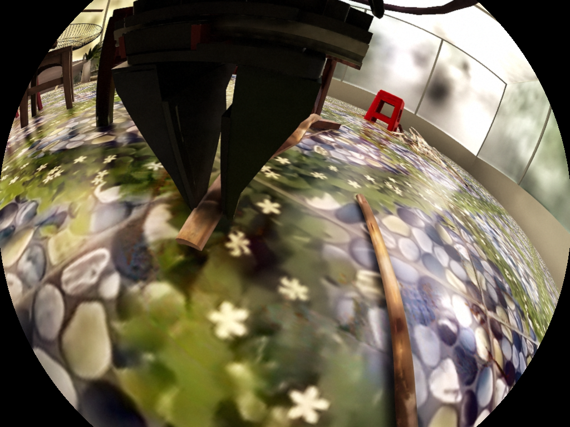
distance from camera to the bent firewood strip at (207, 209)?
It's 96 millimetres away.

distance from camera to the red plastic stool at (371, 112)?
It's 1388 millimetres away.

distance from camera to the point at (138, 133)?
It's 256 millimetres away.

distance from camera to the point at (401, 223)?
It's 240 millimetres away.

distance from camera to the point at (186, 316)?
It's 94 millimetres away.

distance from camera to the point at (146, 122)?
It's 54 millimetres away.

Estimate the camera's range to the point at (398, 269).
Approximately 168 millimetres.

